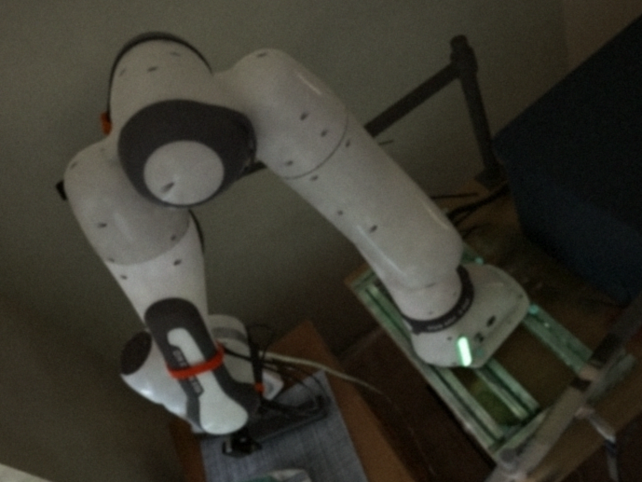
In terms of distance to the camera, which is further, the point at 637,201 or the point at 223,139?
the point at 637,201

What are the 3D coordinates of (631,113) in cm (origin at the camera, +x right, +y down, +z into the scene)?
(49.5, -20.4, 85.3)

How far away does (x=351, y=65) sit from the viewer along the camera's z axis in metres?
1.345

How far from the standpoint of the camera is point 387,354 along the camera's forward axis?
1.910 meters

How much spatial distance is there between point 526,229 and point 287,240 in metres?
0.701

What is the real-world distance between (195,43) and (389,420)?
4.071 ft

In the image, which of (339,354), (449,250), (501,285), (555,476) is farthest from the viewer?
(339,354)

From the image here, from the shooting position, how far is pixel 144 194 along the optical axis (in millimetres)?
510

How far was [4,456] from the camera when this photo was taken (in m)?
0.923

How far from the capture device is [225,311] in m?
1.596

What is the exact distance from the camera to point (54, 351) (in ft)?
4.238

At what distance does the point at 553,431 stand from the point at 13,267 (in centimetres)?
116.1

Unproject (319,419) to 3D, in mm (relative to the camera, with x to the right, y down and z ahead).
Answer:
(-3, 377, 1148)

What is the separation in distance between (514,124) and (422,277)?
0.428 metres

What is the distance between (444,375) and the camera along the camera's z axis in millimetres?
958

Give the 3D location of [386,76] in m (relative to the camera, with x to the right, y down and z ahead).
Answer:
(0.167, -0.412, 1.403)

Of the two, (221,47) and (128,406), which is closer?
(221,47)

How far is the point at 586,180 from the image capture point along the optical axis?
0.812m

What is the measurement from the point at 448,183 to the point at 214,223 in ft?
2.420

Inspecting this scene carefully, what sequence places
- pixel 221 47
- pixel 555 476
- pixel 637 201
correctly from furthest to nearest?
pixel 221 47 > pixel 555 476 > pixel 637 201

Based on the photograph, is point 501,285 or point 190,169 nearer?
point 190,169

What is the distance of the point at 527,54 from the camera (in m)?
1.562

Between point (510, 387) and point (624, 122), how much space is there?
0.466 meters
